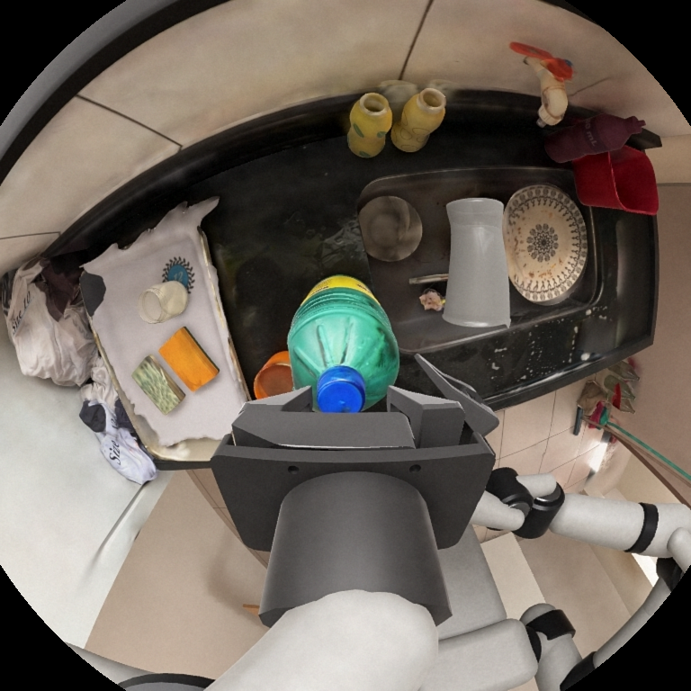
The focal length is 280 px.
the red container seen at (621, 191) to the point at (574, 165) dist ... 0.17 m
viewer distance to the point at (519, 363) ... 0.50 m
far object the tapered container seen at (476, 265) vs the blue bottle cap seen at (337, 389) ... the tapered container
the patterned dirty plate seen at (542, 222) depth (from camera) ... 0.47 m
the blue bottle cap seen at (337, 389) distance from the patterned dirty plate seen at (542, 222) ... 0.60 m
the point at (526, 263) camera distance ... 0.50 m
distance camera to the point at (434, 60) ... 0.19 m
estimated depth of the point at (574, 165) ... 0.34 m
